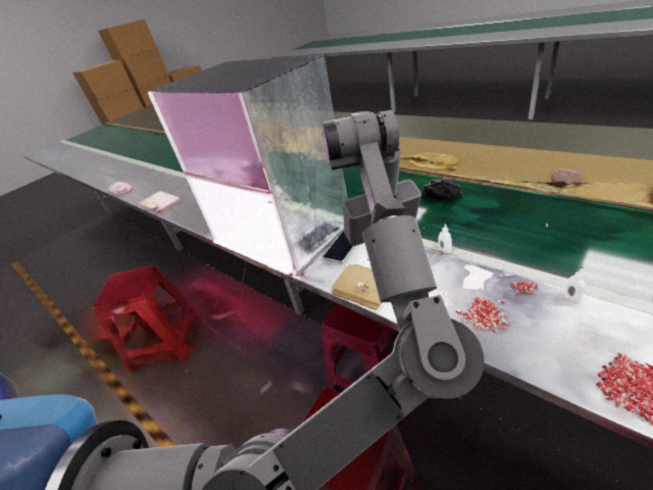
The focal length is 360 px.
How much is the distance from the black smartphone at <336, 256> to the red stool at <111, 298>? Use millimeters.

1293

The surface at <282, 167> and the surface at <394, 410>: distance? Use millimeters.

758

Does the black smartphone at <336, 256> sit beyond the 900 millimeters mark from the camera?

yes

Would you say the red stool at <111, 298> is behind the surface at <611, 153>, depth-wise, from the camera's view?

yes

Okay, the surface at <121, 454> versus the surface at <394, 410>: which one's closer to the camera?

surface at <394, 410>

If I'm looking through this camera, how far away is the surface at <282, 167>? Use millimeters.

970

Range to the surface at <501, 364>? Use millimeters.

772

